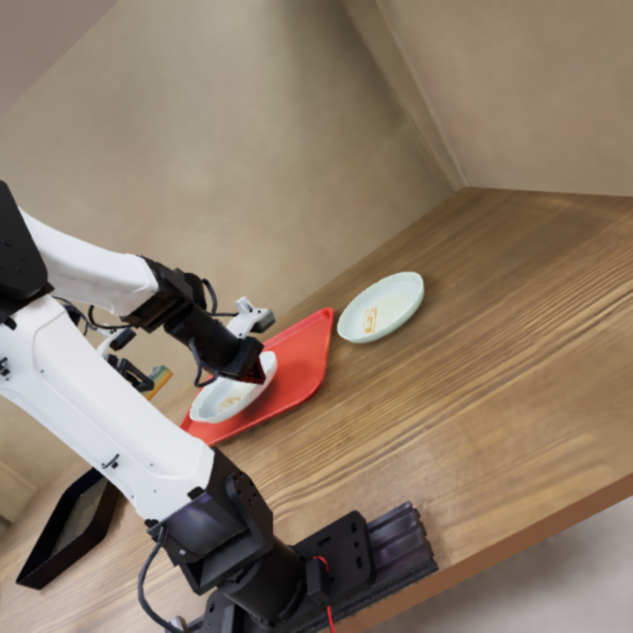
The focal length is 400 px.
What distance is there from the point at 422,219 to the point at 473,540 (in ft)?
2.649

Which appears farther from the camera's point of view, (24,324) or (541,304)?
(541,304)

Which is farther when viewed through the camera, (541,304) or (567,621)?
(567,621)

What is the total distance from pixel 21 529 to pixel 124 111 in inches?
44.22

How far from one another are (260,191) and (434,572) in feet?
2.823

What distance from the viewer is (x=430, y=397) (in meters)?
0.508

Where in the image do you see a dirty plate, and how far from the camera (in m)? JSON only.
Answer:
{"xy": [228, 396], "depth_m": 0.795}

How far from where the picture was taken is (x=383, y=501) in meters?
0.431

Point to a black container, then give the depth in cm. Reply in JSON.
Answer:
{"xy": [94, 495], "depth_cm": 93.2}

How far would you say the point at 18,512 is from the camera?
1208 millimetres

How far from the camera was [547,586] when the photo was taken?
0.912 metres

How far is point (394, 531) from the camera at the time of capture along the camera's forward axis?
1.220 feet

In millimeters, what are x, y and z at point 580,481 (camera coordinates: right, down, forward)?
(216, 135, 328)

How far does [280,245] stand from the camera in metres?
1.036

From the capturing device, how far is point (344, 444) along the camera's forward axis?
21.27 inches

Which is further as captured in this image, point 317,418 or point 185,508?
point 317,418

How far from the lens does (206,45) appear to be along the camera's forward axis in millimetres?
857

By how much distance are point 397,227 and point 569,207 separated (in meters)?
0.444

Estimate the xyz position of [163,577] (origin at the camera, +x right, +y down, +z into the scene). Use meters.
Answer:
(-0.215, 0.366, 0.563)
